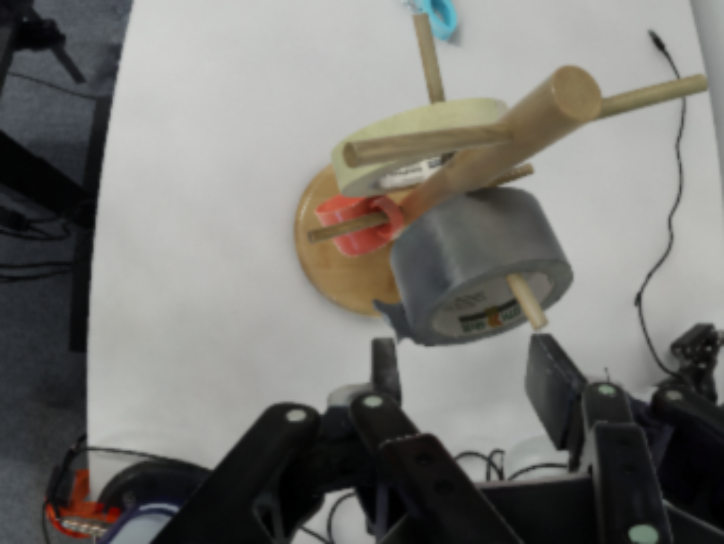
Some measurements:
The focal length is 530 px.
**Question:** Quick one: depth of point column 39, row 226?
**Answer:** 112.4 centimetres

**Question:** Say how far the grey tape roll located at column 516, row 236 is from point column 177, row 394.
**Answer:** 35.0 centimetres

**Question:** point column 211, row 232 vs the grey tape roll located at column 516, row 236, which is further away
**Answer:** point column 211, row 232

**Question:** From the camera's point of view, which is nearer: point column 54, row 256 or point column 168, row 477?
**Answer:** point column 168, row 477

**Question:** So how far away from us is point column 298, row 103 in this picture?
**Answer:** 50.9 centimetres

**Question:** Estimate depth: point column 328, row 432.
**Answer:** 11.9 centimetres

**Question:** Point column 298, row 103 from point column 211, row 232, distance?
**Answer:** 15.6 centimetres

